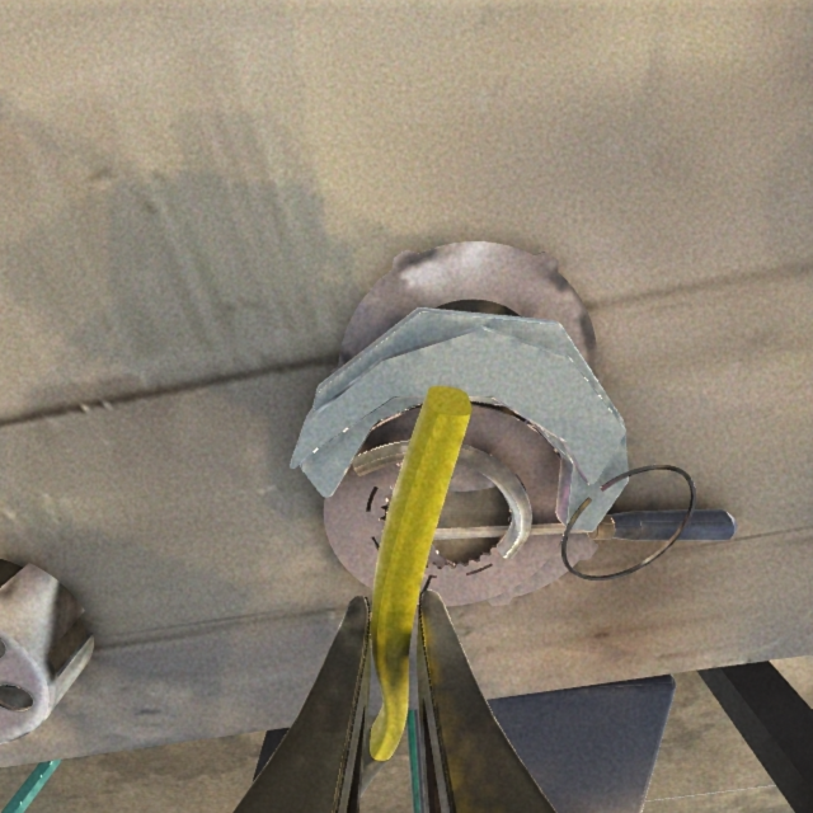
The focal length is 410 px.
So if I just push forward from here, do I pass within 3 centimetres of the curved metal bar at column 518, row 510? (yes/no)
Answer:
No.
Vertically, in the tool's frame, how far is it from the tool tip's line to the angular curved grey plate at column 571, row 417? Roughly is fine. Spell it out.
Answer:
Up two centimetres.
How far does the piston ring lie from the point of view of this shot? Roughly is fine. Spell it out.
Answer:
Eighteen centimetres.
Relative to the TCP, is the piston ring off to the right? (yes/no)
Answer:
Yes.
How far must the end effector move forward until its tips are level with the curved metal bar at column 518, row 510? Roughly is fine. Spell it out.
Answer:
Seven centimetres.
